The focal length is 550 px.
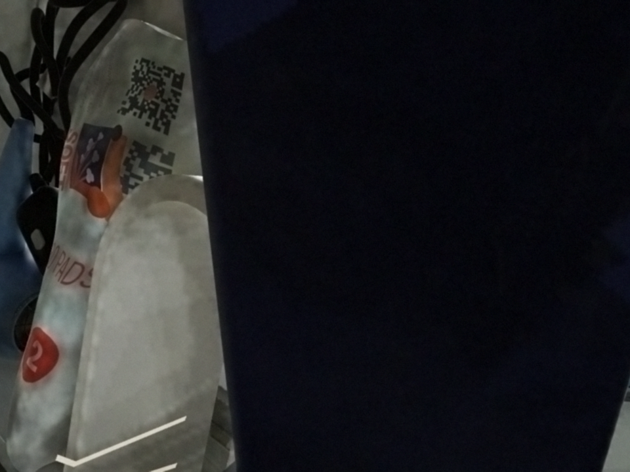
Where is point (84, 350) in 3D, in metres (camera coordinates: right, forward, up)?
(-0.114, 0.267, -0.057)

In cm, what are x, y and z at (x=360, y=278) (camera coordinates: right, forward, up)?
(0.3, 3.1, -0.2)

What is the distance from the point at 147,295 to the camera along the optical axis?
0.918 ft

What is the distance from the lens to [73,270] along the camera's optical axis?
0.28m

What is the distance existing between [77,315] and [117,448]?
0.08 m

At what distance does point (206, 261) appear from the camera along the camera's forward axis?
0.30 meters

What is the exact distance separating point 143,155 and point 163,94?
3.5 centimetres

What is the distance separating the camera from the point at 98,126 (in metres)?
0.30

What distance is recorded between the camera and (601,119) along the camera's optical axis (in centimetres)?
2.6

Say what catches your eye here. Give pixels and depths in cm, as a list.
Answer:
- blue hair dryer (8, 297): 36.4 cm

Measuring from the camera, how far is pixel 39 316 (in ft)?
0.93

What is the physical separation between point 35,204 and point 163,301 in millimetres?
150

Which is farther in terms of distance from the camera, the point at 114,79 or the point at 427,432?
the point at 114,79

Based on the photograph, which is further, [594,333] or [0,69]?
[0,69]

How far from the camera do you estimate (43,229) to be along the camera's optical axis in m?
0.36

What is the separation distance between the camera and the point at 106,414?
11.06 inches

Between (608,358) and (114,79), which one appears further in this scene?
(114,79)
